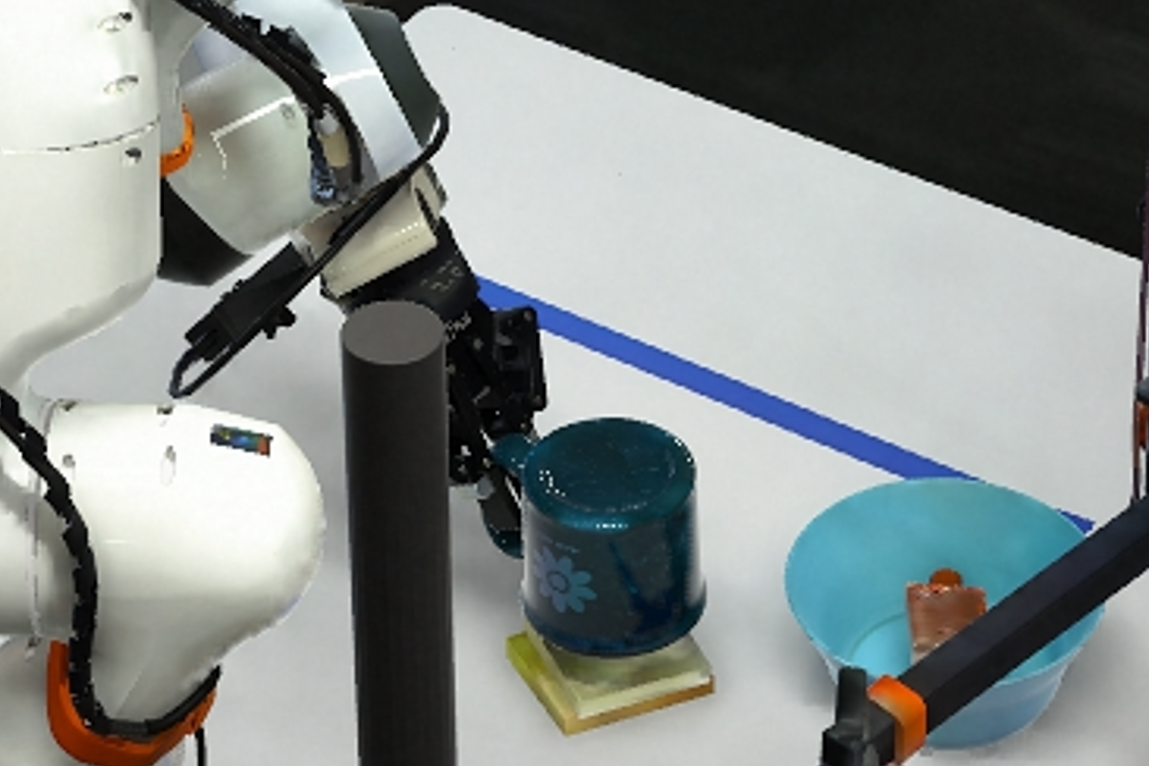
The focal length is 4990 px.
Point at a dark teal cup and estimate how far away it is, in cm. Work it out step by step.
Position in the image: (620, 554)
Edges: (582, 421), (602, 659)
Size in the image = sqrt((602 - 582)^2 + (659 - 421)^2) = 239 px
Actual size: about 13.1 cm
Distance from the camera = focal length * actual size / size in the image = 4990 * 13.1 / 239 = 273.5 cm
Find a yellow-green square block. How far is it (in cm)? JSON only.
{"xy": [541, 685], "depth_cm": 278.3}
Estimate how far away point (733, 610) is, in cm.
284.7
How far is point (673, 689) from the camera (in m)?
2.77
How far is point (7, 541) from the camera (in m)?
2.25
